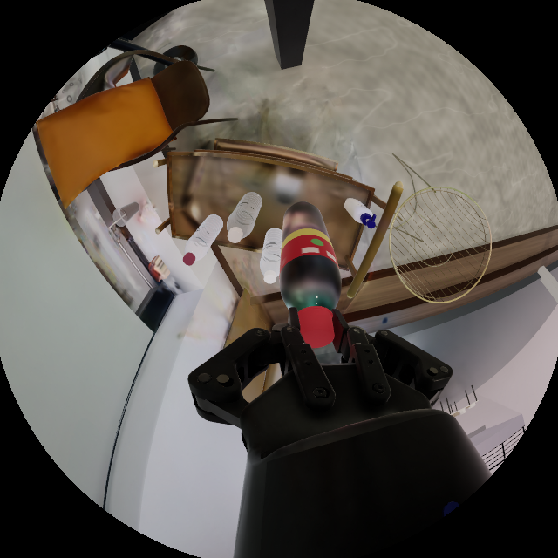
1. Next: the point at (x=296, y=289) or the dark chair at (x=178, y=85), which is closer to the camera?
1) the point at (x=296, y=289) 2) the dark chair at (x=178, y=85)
1
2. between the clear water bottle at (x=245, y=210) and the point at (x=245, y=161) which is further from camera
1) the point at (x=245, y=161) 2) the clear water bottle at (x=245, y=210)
1
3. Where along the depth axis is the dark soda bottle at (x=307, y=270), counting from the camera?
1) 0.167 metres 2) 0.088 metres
1
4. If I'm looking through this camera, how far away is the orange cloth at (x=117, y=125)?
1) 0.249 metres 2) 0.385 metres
2
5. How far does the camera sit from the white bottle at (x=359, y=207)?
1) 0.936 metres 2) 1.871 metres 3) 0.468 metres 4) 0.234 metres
3
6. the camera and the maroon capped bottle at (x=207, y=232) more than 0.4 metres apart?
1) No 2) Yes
2
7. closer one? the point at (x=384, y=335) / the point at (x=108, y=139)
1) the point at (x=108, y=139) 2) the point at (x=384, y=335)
2
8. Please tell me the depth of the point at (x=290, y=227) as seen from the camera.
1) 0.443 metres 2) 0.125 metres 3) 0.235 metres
3
